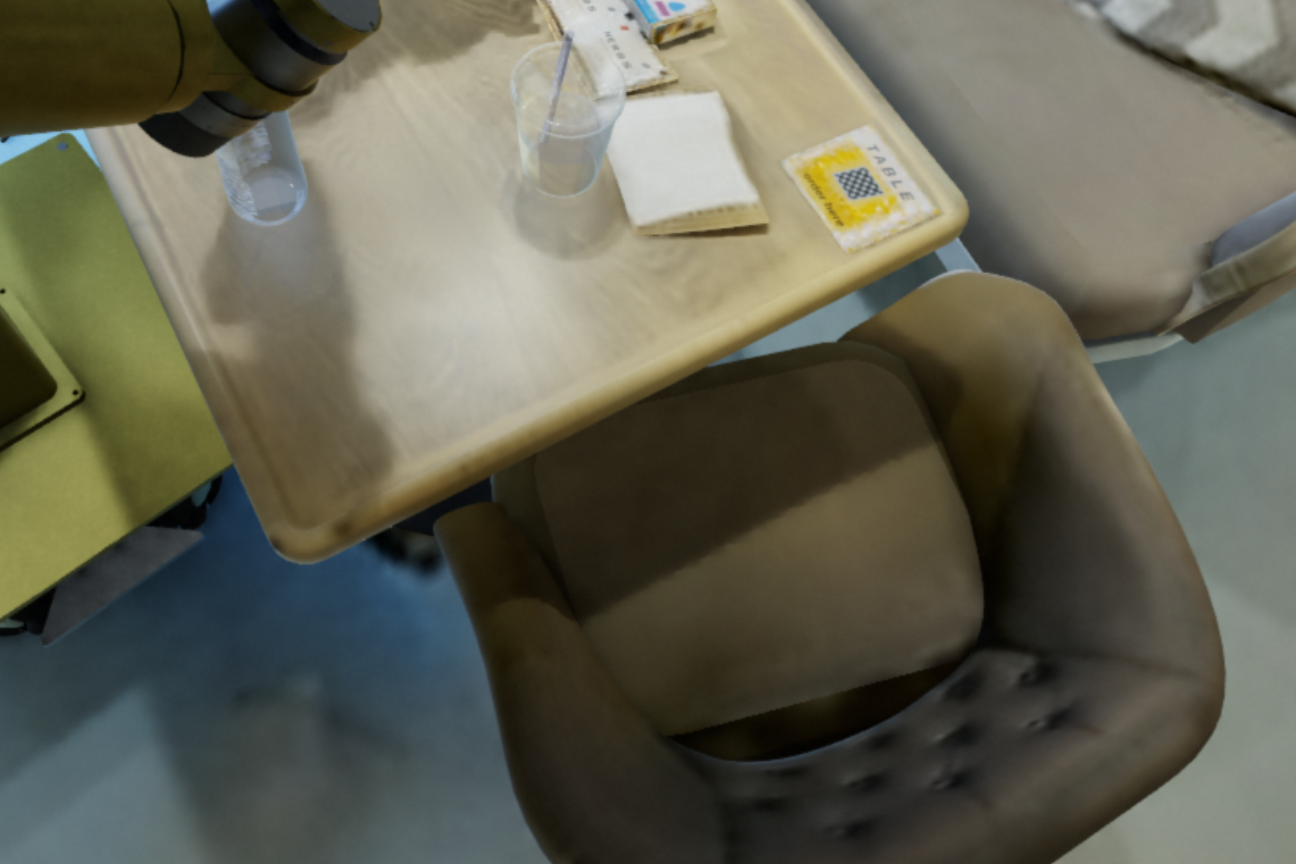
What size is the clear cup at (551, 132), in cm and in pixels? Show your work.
Physical span ≈ 12.9 cm
Opposite edges: (531, 185), (585, 44)
Span in the image = sqrt((585 - 531)^2 + (185 - 44)^2) = 151 px
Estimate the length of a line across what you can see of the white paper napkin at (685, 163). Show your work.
Physical span ≈ 11.3 cm
Opposite edges: (619, 185), (737, 146)
Span in the image = sqrt((737 - 619)^2 + (185 - 146)^2) = 124 px
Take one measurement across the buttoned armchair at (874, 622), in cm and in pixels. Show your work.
Physical span ≈ 60.4 cm
Opposite edges: (517, 801), (1159, 480)
Span in the image = sqrt((1159 - 517)^2 + (801 - 480)^2) = 718 px
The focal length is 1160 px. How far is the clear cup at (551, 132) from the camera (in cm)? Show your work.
Depth = focal length * physical span / span in the image = 1160 * 12.9 / 151 = 99.1 cm
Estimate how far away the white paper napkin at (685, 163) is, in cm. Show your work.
Depth = focal length * physical span / span in the image = 1160 * 11.3 / 124 = 105.7 cm
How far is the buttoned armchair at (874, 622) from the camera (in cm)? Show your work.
Depth = focal length * physical span / span in the image = 1160 * 60.4 / 718 = 97.6 cm
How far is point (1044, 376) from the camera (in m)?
1.110
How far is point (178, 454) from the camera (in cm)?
127.7
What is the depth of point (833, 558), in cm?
111.5
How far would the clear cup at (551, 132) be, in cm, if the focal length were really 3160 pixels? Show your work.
Depth = focal length * physical span / span in the image = 3160 * 12.9 / 151 = 270.0 cm
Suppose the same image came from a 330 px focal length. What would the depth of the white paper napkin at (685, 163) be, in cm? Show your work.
Depth = focal length * physical span / span in the image = 330 * 11.3 / 124 = 30.1 cm
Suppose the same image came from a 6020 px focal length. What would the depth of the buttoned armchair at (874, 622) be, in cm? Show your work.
Depth = focal length * physical span / span in the image = 6020 * 60.4 / 718 = 506.4 cm
